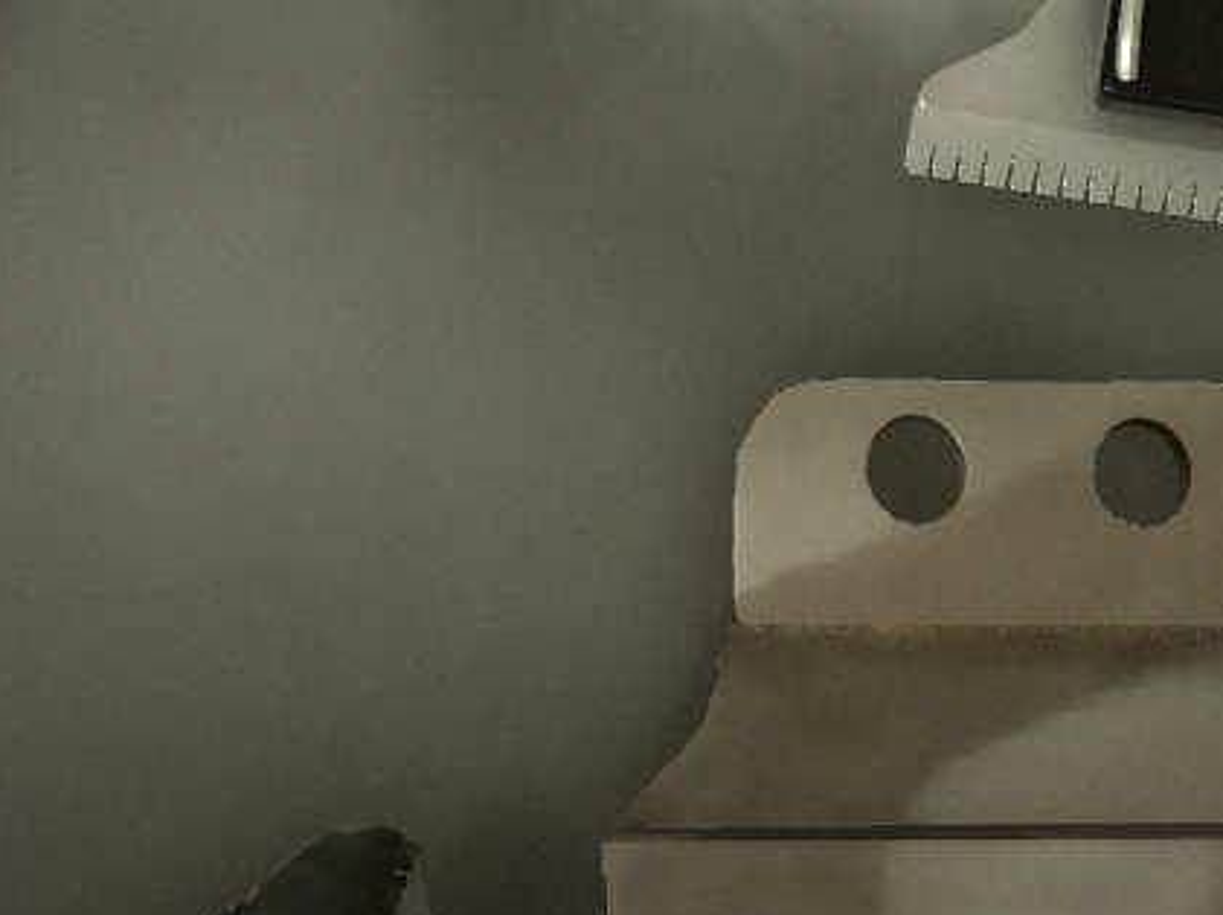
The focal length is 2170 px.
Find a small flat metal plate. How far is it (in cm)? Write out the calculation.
Location: (1207, 669)
Edges: (997, 381), (999, 824)
Span in the image = sqrt((999 - 997)^2 + (824 - 381)^2) = 443 px
Actual span: about 2.0 cm
Depth = focal length * actual span / span in the image = 2170 * 2.0 / 443 = 9.8 cm
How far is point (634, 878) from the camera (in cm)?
9.9
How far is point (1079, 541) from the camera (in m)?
0.099
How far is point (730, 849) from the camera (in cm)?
9.9
